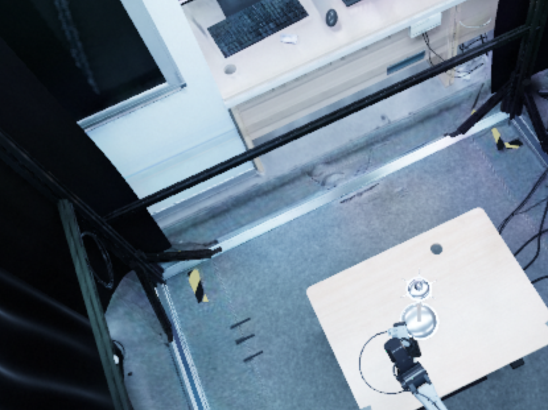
Q1. Please tell me the depth of point (36,17) as seen from the camera. (in meters) Use a full sentence.
A1. In camera coordinates, point (36,17) has a depth of 2.21 m.

Q2. Say the depth of point (305,175). (in meters) Use a full sentence.
A2. The photo places point (305,175) at a depth of 3.51 m.

Q3. Between the silver metal kitchenware seen at (427,317) and point (145,394), which is nearer the lens? Use a full sentence.
A3. Of point (145,394) and the silver metal kitchenware seen at (427,317), the camera is closer to the silver metal kitchenware seen at (427,317).

Q4. farther from camera: point (544,294) or point (338,281)? Use a full sentence.
A4. Between point (338,281) and point (544,294), the one that lies farther from the camera is point (544,294).

Q5. Point (358,211): more than 1 m from the lens or not?
A5. yes

Q6. how far away is the silver metal kitchenware seen at (427,317) from point (305,175)
(in meters) Use a full sentence.
A6. Point (305,175) and the silver metal kitchenware seen at (427,317) are 1.28 m apart.

